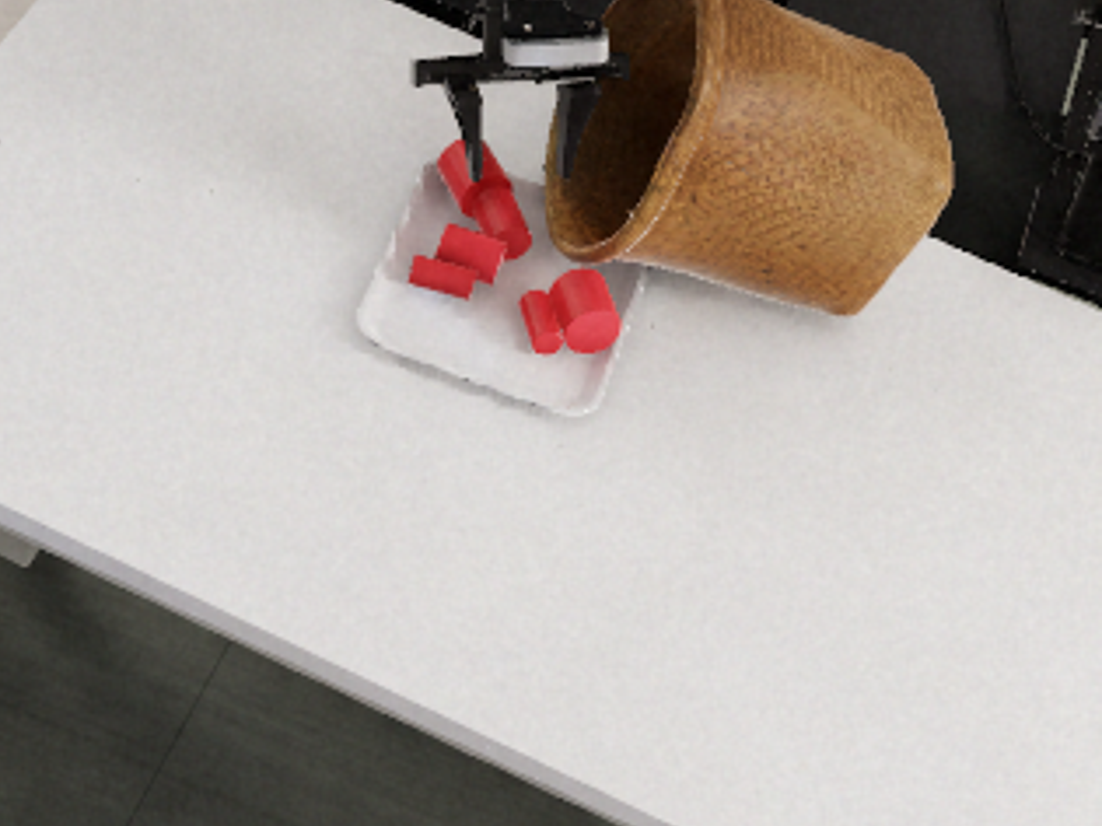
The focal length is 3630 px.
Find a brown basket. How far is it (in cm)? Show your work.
Pixel: (813, 117)
Endpoints: (694, 275), (813, 21)
Size in pixels = sqrt((813 - 694)^2 + (275 - 21)^2) = 280 px
Real size: about 21.5 cm
Depth = focal length * real size / size in pixels = 3630 * 21.5 / 280 = 278.7 cm
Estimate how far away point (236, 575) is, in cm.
252.9
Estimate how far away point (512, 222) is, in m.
2.827
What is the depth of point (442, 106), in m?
2.985
